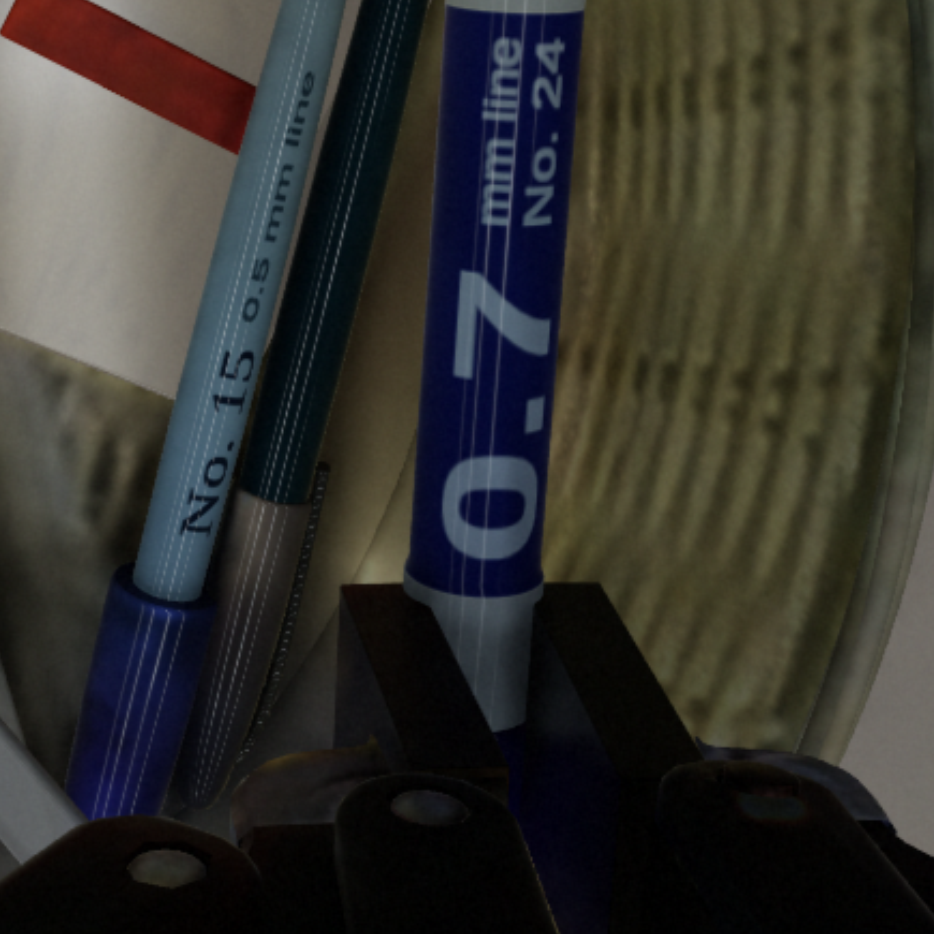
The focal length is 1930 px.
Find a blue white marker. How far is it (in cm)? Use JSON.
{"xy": [518, 3], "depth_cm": 14.6}
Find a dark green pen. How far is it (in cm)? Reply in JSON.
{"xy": [325, 314], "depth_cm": 22.3}
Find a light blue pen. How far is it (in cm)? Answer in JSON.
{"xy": [117, 703], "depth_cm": 23.3}
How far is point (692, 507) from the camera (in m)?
0.201
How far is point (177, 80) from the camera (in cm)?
22.0
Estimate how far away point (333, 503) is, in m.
0.239
